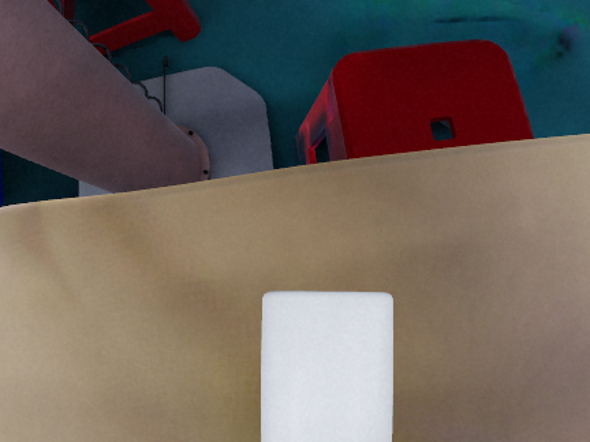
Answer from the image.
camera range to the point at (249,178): 212 mm
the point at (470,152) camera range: 202 mm
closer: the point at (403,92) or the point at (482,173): The point at (482,173)
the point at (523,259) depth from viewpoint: 193 mm
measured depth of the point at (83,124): 473 mm
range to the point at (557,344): 185 mm
